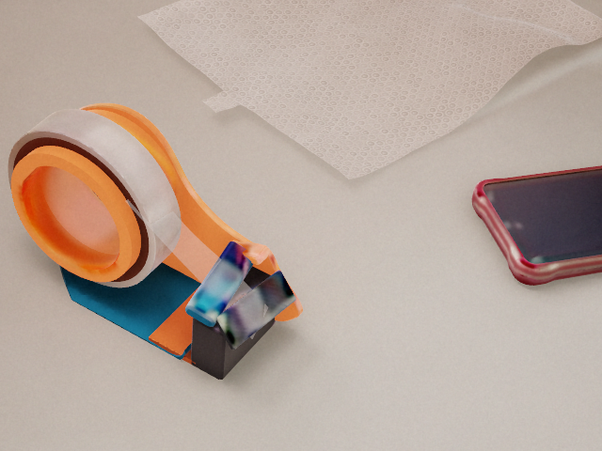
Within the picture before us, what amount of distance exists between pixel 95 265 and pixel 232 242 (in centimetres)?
7.5

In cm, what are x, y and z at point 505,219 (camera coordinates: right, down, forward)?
(11.5, -0.3, 84.2)

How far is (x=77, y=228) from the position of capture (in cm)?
79.2

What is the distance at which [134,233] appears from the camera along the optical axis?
0.74 m

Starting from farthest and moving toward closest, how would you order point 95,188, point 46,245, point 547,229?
point 547,229, point 46,245, point 95,188

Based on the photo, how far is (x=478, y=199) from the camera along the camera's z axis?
854 millimetres

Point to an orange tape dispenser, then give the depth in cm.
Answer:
(184, 298), 79.0 cm

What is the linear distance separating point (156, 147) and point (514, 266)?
211 millimetres

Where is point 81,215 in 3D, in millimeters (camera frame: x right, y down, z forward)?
(-117, -5, 798)

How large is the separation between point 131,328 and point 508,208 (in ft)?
0.75

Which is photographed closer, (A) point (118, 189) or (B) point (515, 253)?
(A) point (118, 189)

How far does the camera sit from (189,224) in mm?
773

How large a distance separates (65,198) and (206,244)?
0.08 metres

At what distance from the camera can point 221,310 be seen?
2.383 feet

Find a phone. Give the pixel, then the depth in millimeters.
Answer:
(566, 217), 849 millimeters

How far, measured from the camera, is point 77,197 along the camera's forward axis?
80.1 centimetres

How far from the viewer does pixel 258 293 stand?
743 millimetres

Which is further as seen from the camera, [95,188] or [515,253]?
[515,253]

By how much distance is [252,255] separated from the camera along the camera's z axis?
2.454 feet
